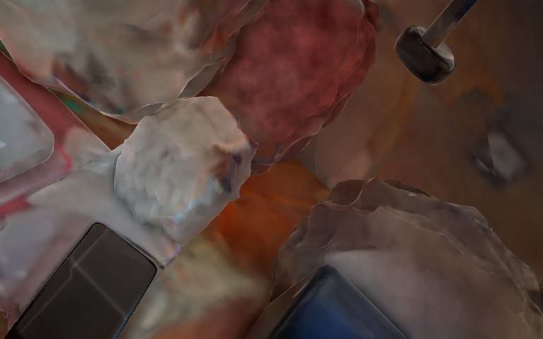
depth to the smartphone at [100, 304]: 23 in
pixel [307, 37] behind pixel [109, 274] (depth): 4 in
the crumpled paper at [215, 155] range from camera: 26 in
pixel [366, 207] observed depth: 28 in
